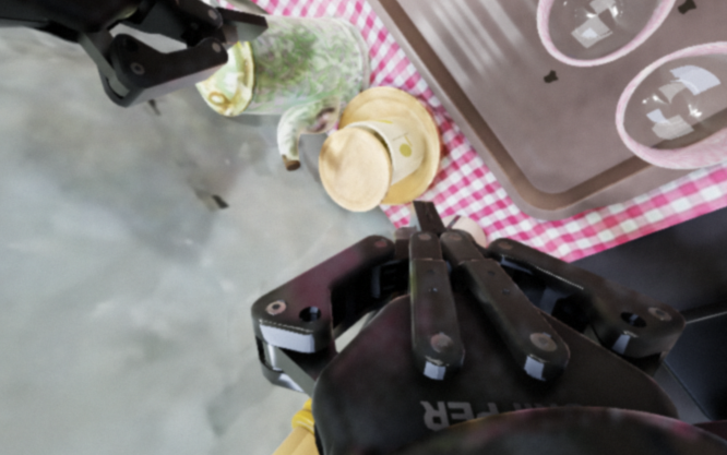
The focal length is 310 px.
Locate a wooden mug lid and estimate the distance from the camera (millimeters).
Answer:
(348, 150), 355 millimeters

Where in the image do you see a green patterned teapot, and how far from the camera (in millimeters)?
(328, 64), 365 millimeters

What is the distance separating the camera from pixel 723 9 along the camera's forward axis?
241mm

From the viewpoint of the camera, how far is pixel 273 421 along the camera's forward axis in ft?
0.865

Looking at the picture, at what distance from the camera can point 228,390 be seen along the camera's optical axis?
0.836ft

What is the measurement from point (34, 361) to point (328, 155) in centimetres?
29.0

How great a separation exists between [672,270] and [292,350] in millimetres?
420

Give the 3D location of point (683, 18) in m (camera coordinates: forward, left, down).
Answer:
(0.253, -0.268, -0.175)

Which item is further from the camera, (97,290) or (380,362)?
(97,290)

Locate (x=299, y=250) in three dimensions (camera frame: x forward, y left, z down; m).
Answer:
(0.361, 0.072, 0.026)

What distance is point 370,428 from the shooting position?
63 millimetres

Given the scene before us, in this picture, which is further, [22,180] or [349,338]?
[349,338]

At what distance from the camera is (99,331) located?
224 millimetres

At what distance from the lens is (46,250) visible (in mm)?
226

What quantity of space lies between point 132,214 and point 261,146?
0.176 m

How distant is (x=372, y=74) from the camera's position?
421 mm

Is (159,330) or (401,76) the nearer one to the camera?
(159,330)

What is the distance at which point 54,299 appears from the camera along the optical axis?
21.7 centimetres

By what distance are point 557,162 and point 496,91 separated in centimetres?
10.4
